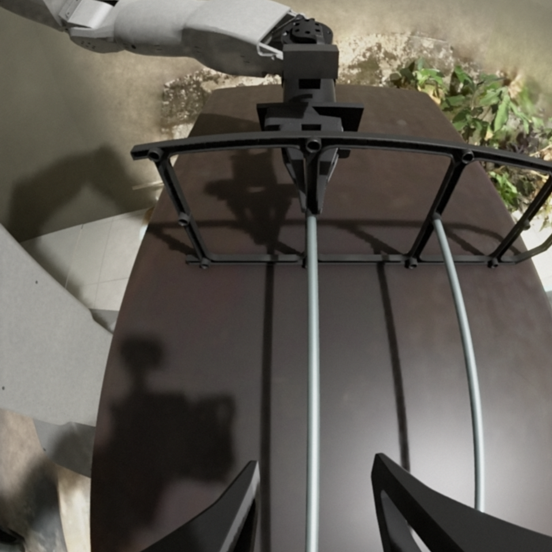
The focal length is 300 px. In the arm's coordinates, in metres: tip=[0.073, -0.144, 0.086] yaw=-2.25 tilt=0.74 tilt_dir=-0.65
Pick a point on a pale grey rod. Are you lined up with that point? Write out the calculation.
Pale grey rod: at (310, 543)
Where the gripper would land if lowered straight down: (309, 457)
Offset right in the image ≈ 0.000 m
Offset up in the image ≈ -0.065 m
Image right, in the arm's axes = (cos(yaw), sin(yaw)) = (cos(-2.25), sin(-2.25)) = (-0.628, -0.778)
Image up, in the arm's axes = (-sin(yaw), cos(yaw)) = (0.778, -0.628)
Move = offset right * image right + offset up * image up = 0.000 * (-0.628, -0.778) + (-0.065) * (0.778, -0.628) = (-0.051, 0.041) m
Goal = tip + move = (0.073, -0.144) + (-0.051, 0.041) = (0.022, -0.103) m
Length of the move = sqrt((-0.051)^2 + 0.041^2) = 0.065 m
Lined up (within 0.02 m)? 0.065 >= 0.02, so no
